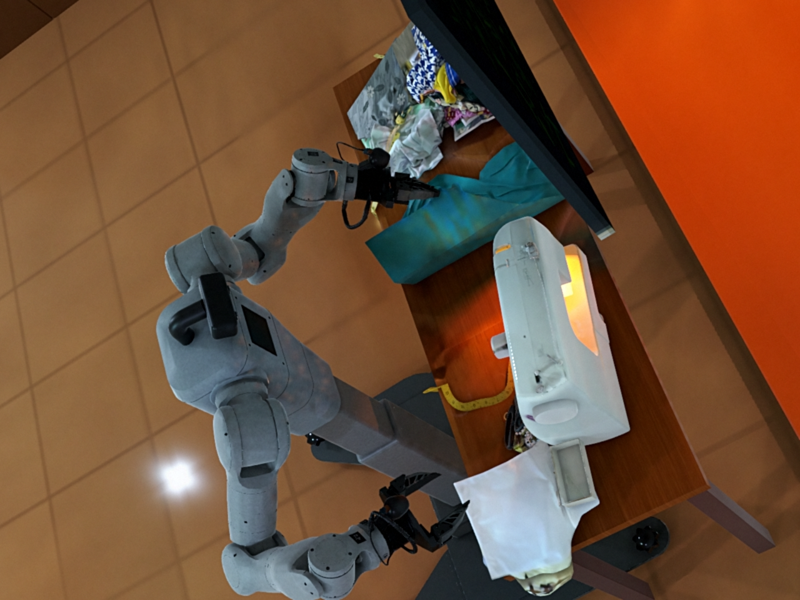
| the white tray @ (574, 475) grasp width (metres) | 0.06 |
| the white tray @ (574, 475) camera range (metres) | 2.16 |
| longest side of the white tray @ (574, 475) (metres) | 0.12 |
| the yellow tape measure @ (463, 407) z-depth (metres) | 2.37 |
